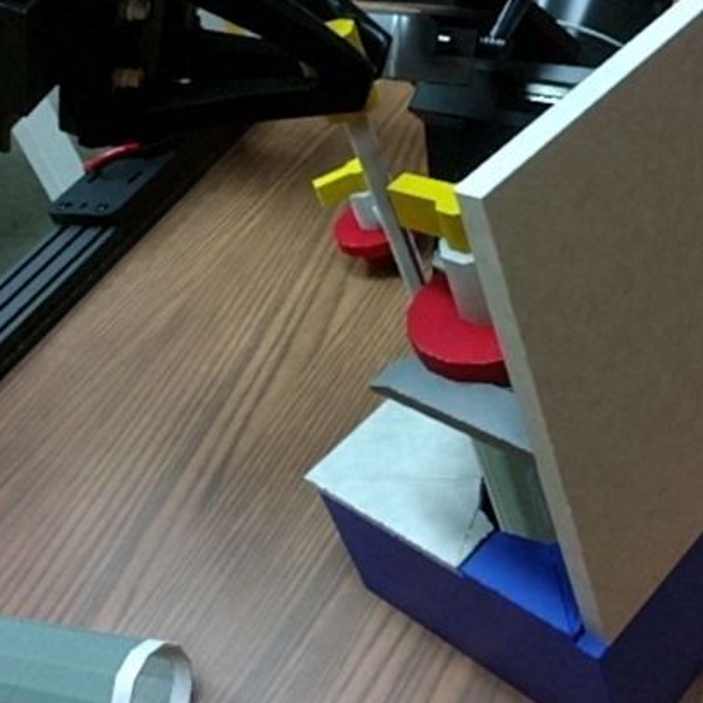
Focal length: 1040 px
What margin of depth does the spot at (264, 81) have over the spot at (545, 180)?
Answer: About 0.075m
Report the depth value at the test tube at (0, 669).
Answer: About 0.399m
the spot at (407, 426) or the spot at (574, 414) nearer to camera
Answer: The spot at (574, 414)
